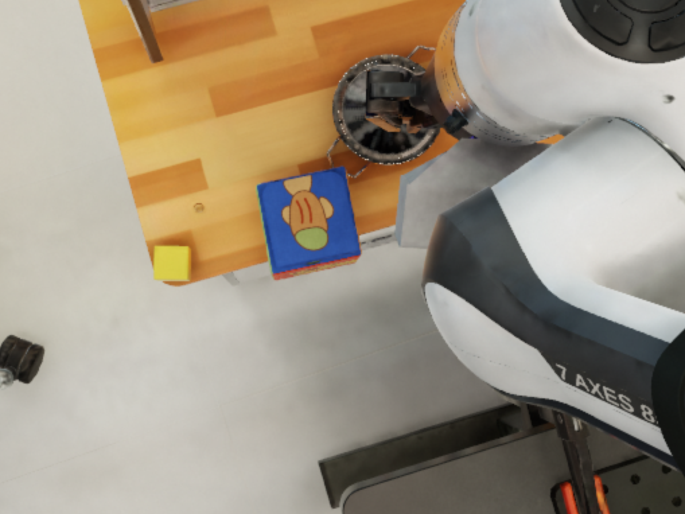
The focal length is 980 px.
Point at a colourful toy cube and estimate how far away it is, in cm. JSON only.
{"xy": [304, 222], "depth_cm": 79.8}
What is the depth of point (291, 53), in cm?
89.2
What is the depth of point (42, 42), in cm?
145.1
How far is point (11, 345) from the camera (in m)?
1.358
